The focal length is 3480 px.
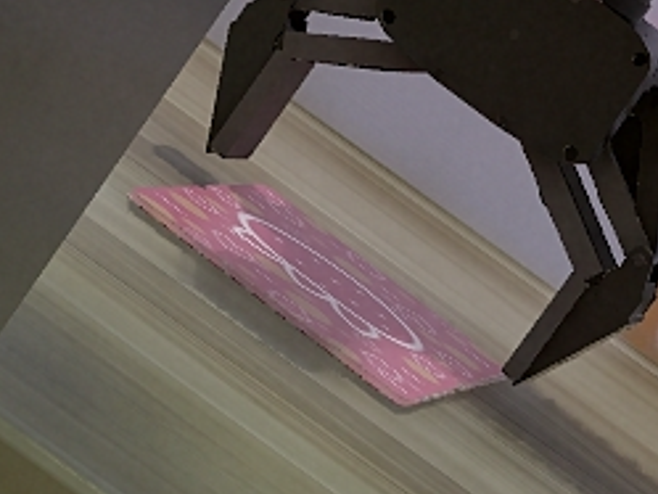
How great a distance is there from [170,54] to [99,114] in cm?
2.4

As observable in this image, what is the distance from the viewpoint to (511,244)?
1.31 m

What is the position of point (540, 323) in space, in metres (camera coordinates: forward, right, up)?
(1.030, 0.063, -0.023)

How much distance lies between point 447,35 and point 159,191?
10.0cm

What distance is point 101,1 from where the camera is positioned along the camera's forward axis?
47.9 centimetres

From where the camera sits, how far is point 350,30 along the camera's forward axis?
51.27 inches

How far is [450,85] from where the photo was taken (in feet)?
3.35

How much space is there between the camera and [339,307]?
1004 mm

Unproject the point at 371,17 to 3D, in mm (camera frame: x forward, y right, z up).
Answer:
(1056, 13, 70)

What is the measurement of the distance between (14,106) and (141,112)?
0.289 feet

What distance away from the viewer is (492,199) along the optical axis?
51.46 inches

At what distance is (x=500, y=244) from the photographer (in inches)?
51.62

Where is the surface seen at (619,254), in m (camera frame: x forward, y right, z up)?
(1.300, 0.109, -0.003)

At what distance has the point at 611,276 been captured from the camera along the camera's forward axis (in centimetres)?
102.5

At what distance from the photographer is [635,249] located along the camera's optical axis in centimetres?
102.3
